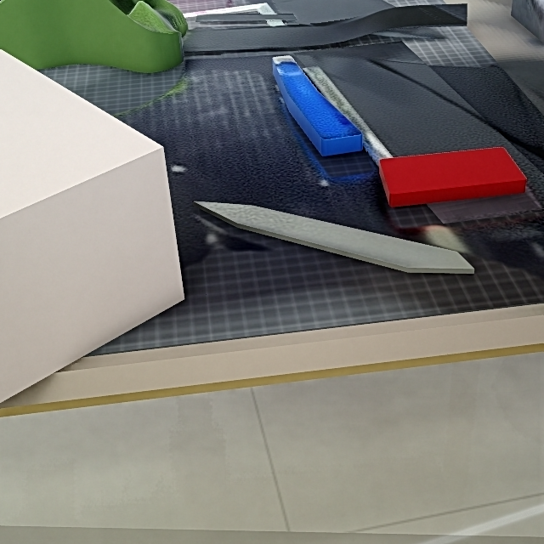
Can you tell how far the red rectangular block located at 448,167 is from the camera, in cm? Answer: That's 59.9 centimetres.
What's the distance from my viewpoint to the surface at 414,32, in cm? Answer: 83.7 centimetres.
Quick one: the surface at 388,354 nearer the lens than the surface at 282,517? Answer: yes
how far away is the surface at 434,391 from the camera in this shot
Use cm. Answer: Close to 151.9 centimetres.
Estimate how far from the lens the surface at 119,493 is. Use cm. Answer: That's 137.1 centimetres.
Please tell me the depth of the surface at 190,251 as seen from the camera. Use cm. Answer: Estimated at 55.1 centimetres.
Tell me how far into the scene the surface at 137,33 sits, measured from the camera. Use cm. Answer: Around 76.8 centimetres.
